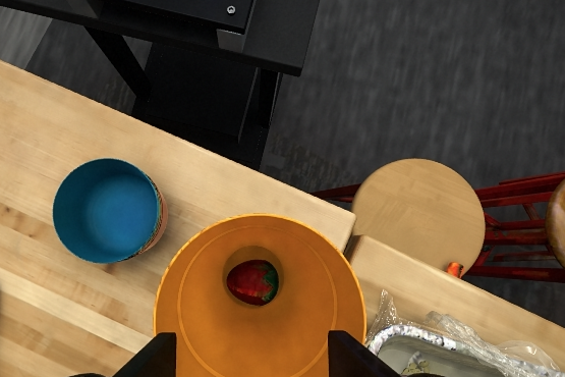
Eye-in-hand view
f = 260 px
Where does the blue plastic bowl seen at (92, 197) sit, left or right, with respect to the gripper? Left, no doubt.
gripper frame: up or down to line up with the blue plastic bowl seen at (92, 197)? Shift up.
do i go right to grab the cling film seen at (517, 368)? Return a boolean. true
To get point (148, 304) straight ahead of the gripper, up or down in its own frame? Move down.
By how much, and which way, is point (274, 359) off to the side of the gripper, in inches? Roughly 0.6 inches to the right for point (274, 359).
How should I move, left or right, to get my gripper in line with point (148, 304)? From what I can see, left.
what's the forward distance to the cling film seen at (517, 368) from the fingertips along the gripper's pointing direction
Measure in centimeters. 16.4 centimeters more.
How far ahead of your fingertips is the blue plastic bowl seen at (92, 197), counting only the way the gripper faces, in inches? 8.8 inches from the fingertips.
